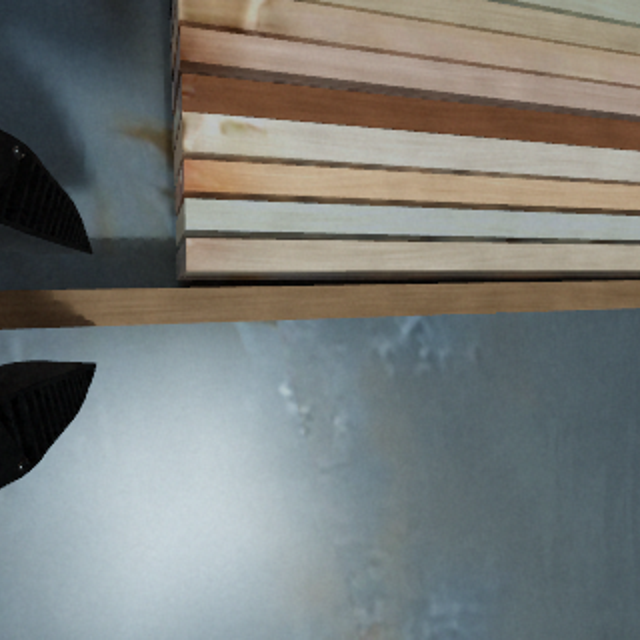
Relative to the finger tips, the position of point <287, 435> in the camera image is lower.
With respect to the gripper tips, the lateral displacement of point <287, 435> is 2.6 in to the right.
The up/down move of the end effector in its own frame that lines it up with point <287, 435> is 2.8 in down.
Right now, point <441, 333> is 8.5 in from the gripper tips.
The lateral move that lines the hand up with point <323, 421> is 3.3 in to the right.
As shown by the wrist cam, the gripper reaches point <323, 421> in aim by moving down.
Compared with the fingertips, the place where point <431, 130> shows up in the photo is higher.
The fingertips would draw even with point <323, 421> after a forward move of 4.8 in.
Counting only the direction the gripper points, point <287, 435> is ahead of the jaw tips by 4.5 in.
